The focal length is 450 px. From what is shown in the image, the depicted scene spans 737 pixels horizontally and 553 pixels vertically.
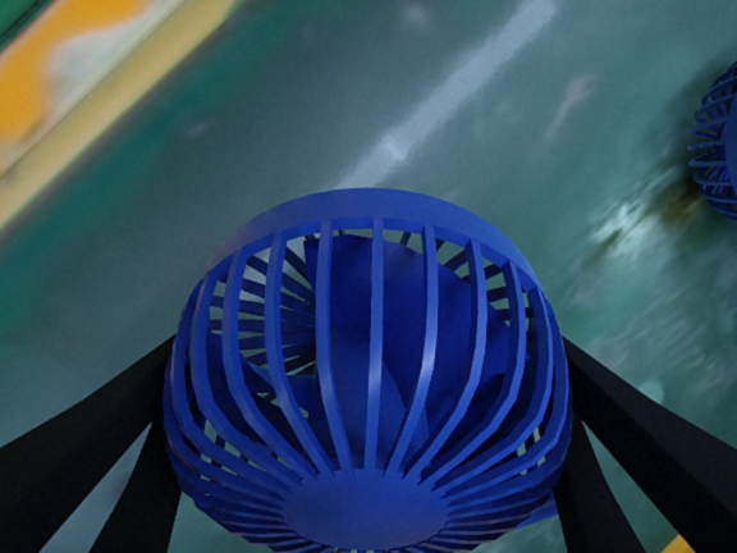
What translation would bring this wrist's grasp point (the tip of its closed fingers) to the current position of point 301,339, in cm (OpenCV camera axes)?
(-1.7, -0.1, 0.2)

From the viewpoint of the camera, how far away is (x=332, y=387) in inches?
2.48

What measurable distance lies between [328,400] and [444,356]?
28 mm

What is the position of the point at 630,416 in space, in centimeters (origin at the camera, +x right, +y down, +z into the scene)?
(4.2, 2.2, 7.3)

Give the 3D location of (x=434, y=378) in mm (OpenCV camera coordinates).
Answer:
(12, 19, 83)

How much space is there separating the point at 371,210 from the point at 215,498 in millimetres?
60

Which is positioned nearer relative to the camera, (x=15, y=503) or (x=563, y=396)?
(x=15, y=503)

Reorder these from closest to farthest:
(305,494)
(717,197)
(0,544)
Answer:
(0,544) → (305,494) → (717,197)

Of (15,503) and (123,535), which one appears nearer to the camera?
(15,503)

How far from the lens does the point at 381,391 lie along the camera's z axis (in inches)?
3.40

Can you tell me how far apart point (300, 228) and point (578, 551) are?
0.276ft

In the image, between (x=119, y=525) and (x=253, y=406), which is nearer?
(x=253, y=406)

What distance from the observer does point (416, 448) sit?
0.081 meters

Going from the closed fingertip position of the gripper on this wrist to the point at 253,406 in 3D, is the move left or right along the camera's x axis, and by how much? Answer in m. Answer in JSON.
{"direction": "left", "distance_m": 0.017}

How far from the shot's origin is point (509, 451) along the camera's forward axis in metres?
0.070

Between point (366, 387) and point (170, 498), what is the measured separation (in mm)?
50

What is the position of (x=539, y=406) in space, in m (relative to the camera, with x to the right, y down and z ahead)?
(0.027, 0.020, 0.070)

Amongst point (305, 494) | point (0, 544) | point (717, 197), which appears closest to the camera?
point (0, 544)

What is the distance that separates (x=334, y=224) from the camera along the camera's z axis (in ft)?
0.257

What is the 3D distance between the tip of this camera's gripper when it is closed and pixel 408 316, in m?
0.029

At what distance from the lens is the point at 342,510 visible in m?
0.077

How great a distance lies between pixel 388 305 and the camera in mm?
89

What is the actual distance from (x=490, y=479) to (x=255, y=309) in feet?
0.207

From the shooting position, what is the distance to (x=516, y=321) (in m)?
0.073

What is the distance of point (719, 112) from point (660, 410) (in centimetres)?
20.6

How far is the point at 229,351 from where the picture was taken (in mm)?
68

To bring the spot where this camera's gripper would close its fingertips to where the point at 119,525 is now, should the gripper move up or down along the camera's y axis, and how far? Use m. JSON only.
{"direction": "down", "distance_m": 0.032}
